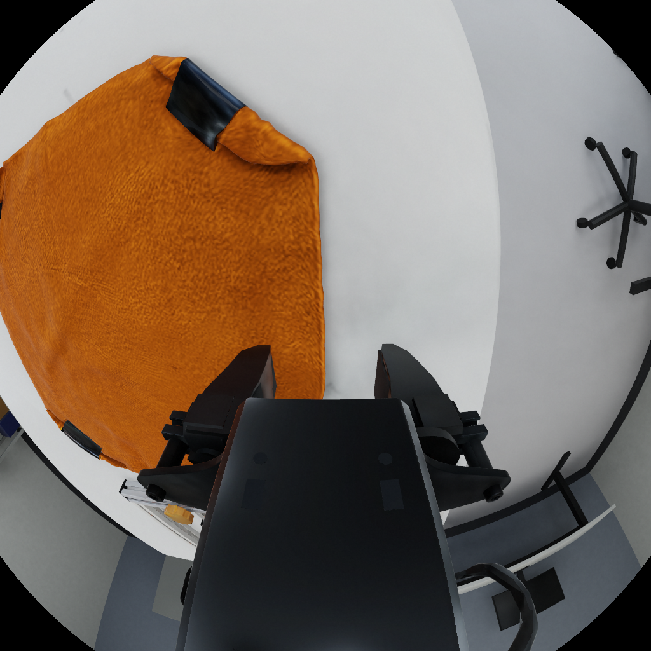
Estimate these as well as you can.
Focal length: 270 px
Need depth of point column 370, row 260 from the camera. 0.121 meters
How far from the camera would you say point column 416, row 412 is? 0.071 meters
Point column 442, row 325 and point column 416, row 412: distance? 0.080 meters
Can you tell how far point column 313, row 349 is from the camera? 0.137 meters
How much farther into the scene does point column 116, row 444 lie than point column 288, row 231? 0.073 meters
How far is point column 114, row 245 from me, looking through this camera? 0.109 meters
